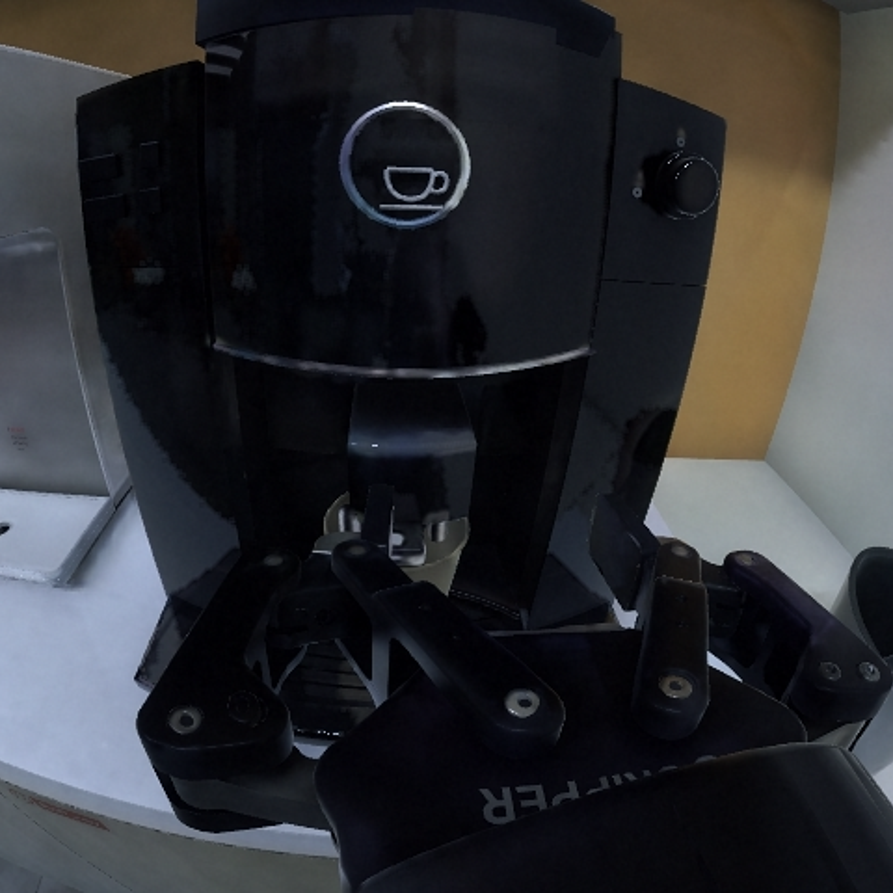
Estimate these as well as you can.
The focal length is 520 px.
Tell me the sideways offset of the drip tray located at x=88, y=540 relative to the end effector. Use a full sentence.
To line the gripper up with the drip tray located at x=88, y=540, it needs to move 0.283 m left.
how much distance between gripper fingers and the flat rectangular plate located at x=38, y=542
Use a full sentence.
Measured at the fingertips, my distance to the flat rectangular plate located at x=38, y=542 is 0.371 m.
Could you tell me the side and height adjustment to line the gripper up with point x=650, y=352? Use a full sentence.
The lateral and vertical move bringing the gripper in line with point x=650, y=352 is 0.078 m right and 0.045 m up.
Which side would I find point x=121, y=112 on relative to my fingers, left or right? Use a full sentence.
To line up with point x=121, y=112, the gripper must shift left.
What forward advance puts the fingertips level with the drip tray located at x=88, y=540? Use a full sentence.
The approach-axis offset between the TCP and the drip tray located at x=88, y=540 is 0.169 m.
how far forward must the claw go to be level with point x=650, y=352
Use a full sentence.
The forward offset of point x=650, y=352 from the gripper's fingertips along the gripper's pointing direction is 0.055 m.
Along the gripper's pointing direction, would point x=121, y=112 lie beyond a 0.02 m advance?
Yes
